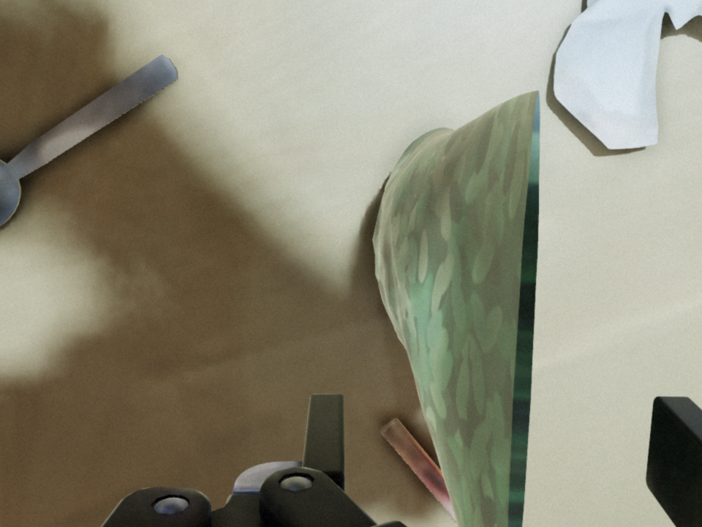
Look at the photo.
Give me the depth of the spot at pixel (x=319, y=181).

Approx. 36.6 centimeters.

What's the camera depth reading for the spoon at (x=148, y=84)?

Approx. 35.4 centimeters.

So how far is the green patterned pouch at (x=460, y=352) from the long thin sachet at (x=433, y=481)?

Approx. 19.7 centimeters.

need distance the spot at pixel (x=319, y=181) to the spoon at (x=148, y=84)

Approx. 9.1 centimeters.

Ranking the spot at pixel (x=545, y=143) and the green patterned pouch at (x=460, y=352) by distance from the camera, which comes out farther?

The spot at pixel (x=545, y=143).

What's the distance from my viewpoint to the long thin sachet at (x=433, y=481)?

Approx. 39.5 centimeters.

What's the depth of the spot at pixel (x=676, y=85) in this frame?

Approx. 35.2 centimeters.

